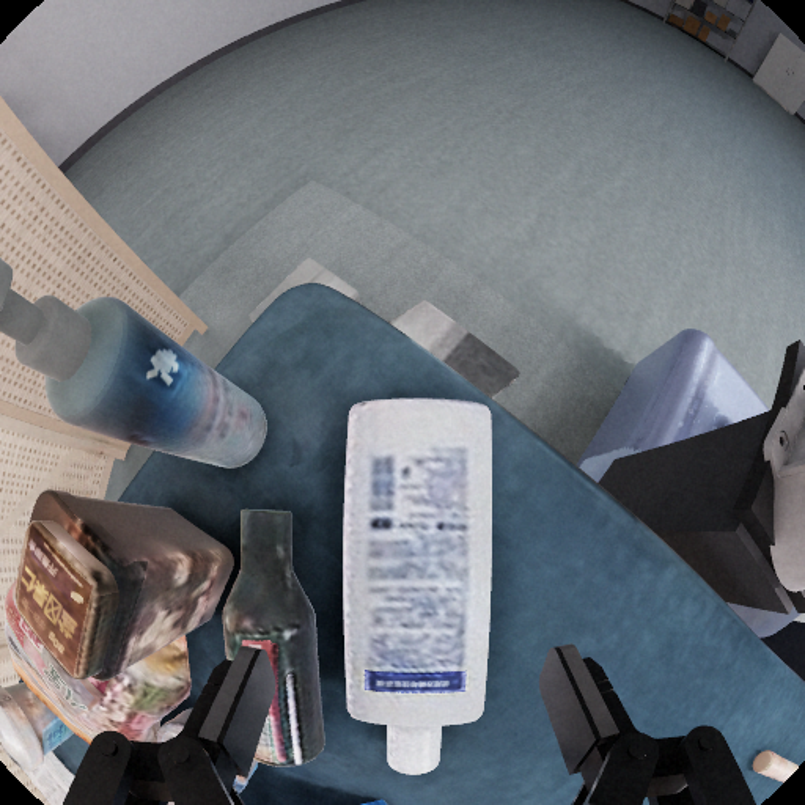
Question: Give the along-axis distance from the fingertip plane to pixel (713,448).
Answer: Around 8.0 inches.

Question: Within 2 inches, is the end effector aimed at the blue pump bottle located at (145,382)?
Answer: No.

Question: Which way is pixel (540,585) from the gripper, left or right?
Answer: Right.

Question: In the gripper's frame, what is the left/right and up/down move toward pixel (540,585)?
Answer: 3.1 inches right, then 1.6 inches down.

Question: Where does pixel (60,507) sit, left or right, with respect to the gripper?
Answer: Left.

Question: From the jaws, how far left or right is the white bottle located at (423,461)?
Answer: 0.3 inches right.

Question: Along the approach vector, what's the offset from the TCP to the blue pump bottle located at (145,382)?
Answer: Around 0.9 inches.

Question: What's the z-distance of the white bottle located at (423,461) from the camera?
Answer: Around 6.9 inches.

